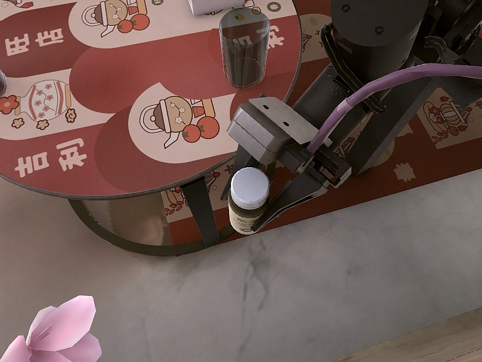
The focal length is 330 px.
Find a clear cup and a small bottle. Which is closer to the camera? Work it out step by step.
Clear cup: at (245, 58), depth ≈ 44.9 cm
Small bottle: at (255, 197), depth ≈ 27.4 cm
Compare the depths: 27.4 < 44.9
Answer: small bottle
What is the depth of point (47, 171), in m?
0.457
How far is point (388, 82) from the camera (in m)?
0.184
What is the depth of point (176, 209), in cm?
88.4
